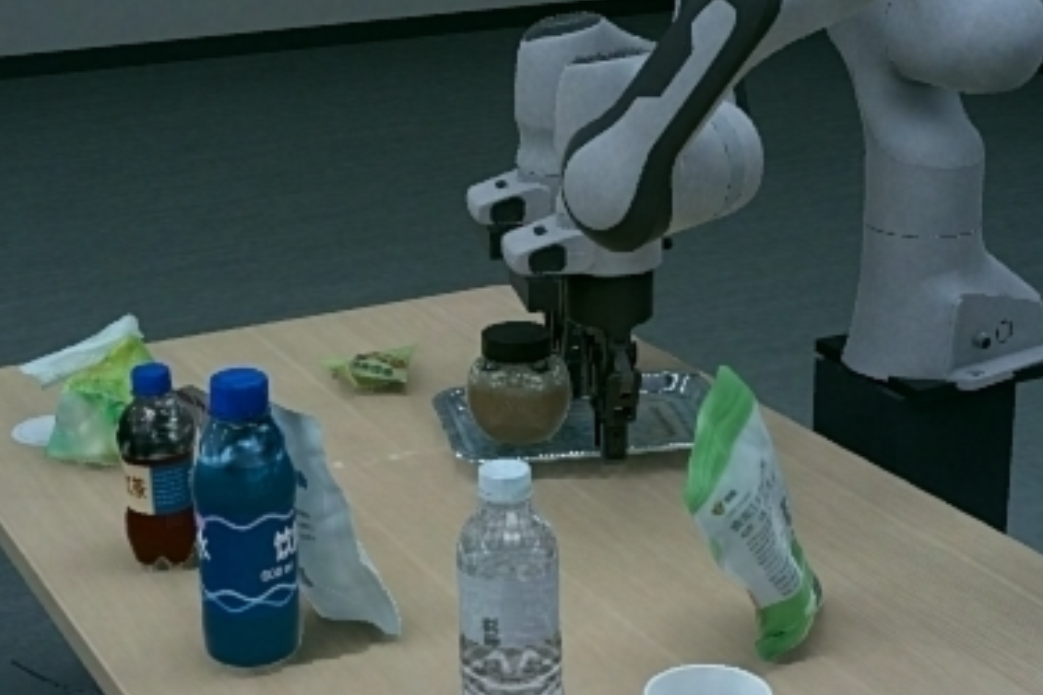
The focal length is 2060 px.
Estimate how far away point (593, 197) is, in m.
1.540
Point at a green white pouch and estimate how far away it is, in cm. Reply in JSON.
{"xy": [740, 472], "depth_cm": 139.6}
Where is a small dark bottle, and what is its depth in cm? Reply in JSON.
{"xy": [148, 447], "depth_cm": 155.3}
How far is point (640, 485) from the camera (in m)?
1.743
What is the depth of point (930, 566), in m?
1.587
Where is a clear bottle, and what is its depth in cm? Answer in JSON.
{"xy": [507, 593], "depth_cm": 119.9}
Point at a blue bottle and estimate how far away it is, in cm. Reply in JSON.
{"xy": [236, 582], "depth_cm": 140.7}
